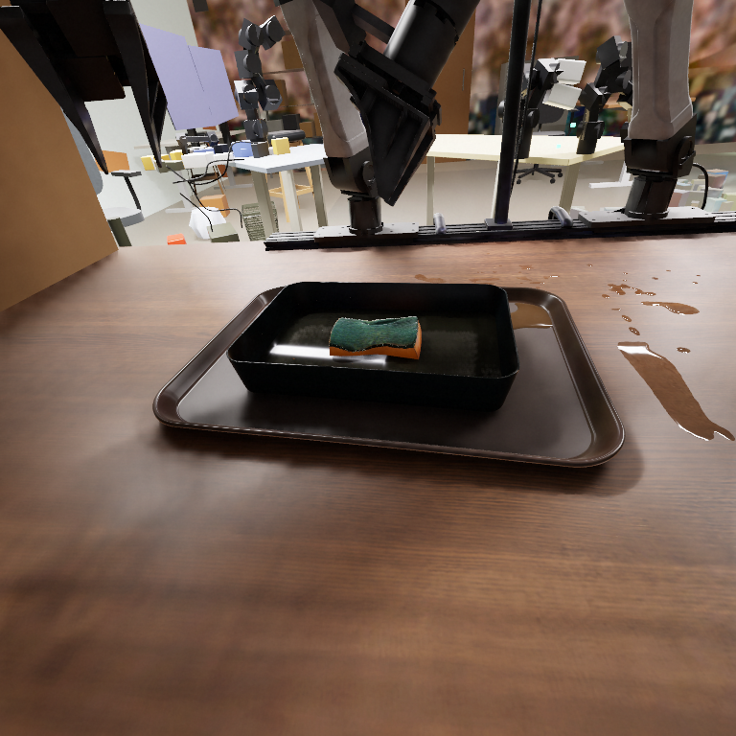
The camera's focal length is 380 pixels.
In terms of distance from the camera, by what margin does point (x=559, y=67) exceed the small black tray near (x=461, y=315)?
1) 87.2 cm
2) 381.6 cm
3) 182.4 cm
4) 798.4 cm
=> 1
Estimate depth: the large dark brown tray near (x=563, y=384).
1) 68.3 cm
2) 35.6 cm
=> 2
Which is closest to the camera between point (x=676, y=459) and point (x=178, y=396)?
1) point (x=178, y=396)
2) point (x=676, y=459)
=> 2
